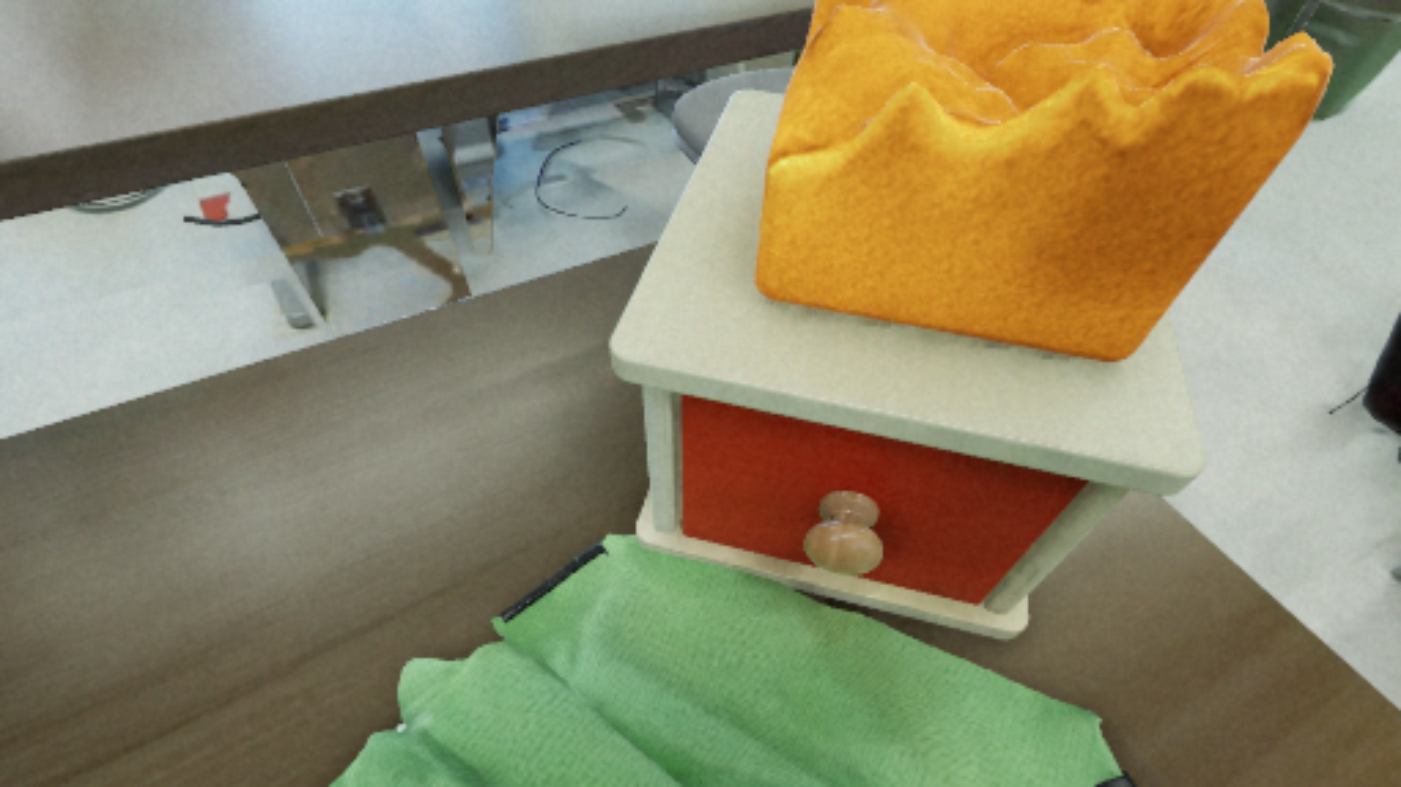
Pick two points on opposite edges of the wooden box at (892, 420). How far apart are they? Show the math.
Real size ~ 14.5 cm
Edge pixels: (639, 281), (1090, 529)
Size in the image = sqrt((1090 - 639)**2 + (529 - 281)**2) = 515 px
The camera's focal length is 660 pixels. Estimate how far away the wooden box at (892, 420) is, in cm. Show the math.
Distance from the camera = focal length * real size / size in the image = 660 * 14.5 / 515 = 18.6 cm
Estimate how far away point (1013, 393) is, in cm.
16.5
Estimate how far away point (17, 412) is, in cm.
114.6
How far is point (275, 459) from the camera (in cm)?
27.7
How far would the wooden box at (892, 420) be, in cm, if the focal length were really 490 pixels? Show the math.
Distance from the camera = focal length * real size / size in the image = 490 * 14.5 / 515 = 13.8 cm
